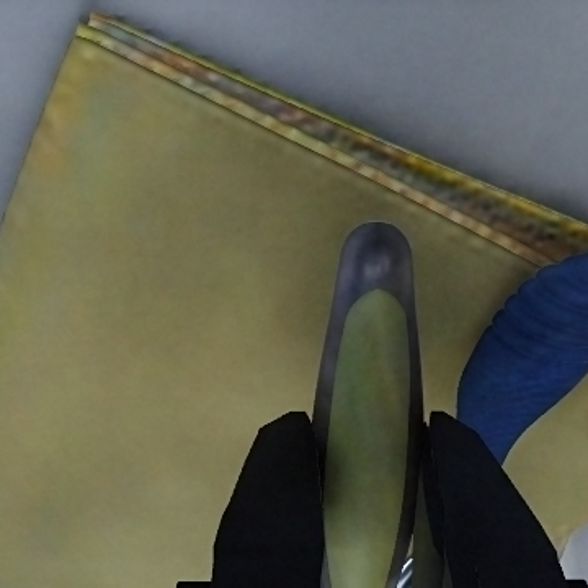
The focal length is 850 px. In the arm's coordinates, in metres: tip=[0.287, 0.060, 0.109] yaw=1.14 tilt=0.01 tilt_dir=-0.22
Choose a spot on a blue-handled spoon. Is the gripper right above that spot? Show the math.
Blue-handled spoon: pixel (510, 376)
Going straight down, the gripper lands at: (352, 359)
Gap right in the picture ~ 0.031 m
Gap up in the picture ~ 0.004 m
Picture right, in the arm's axes = (cos(yaw), sin(yaw)) = (cos(1.14), sin(1.14)) = (0.418, 0.909)
Picture up, in the arm's axes = (-sin(yaw), cos(yaw)) = (-0.909, 0.418)
Move = gap right * picture right + gap up * picture up = 0.031 * (0.418, 0.909) + 0.004 * (-0.909, 0.418) = (0.009, 0.030) m
Goal = tip + move = (0.287, 0.060) + (0.009, 0.030) = (0.296, 0.090) m
Distance to move = sqrt(0.009**2 + 0.030**2) = 0.031 m
Lined up (within 0.02 m)? 0.031 >= 0.02, so no
